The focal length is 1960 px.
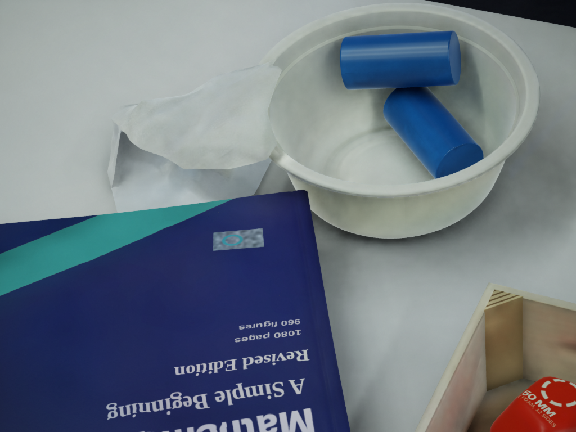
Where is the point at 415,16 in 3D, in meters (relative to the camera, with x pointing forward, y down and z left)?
(1.073, -0.109, -0.070)

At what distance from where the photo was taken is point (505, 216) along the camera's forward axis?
1.037 m

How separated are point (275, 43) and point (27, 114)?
5.99 inches

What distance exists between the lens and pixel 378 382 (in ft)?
3.152

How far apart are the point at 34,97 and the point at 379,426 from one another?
0.325m

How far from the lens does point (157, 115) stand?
1.020 meters

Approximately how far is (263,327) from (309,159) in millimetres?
166

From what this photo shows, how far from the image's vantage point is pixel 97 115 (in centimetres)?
112.3

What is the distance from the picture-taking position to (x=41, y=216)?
106.6 cm

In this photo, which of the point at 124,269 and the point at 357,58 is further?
the point at 357,58

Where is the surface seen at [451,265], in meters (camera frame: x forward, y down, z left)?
(1.014, 0.026, -0.085)

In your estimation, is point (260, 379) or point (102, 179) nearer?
point (260, 379)

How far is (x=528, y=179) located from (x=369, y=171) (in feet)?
0.282

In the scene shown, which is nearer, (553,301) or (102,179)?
(553,301)

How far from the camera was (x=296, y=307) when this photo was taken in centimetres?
94.1

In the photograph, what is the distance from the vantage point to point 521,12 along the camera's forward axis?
2.357 m

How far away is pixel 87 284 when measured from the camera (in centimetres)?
96.0
